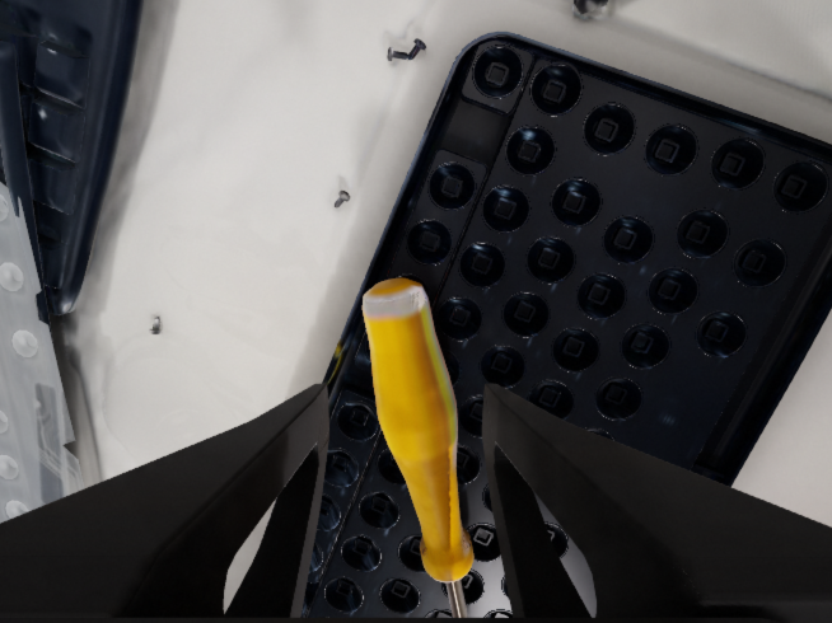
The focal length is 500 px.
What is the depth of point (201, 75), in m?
0.18
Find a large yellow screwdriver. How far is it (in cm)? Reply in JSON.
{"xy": [409, 415], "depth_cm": 14.2}
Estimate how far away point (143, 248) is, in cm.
19.1
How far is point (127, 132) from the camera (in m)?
0.18
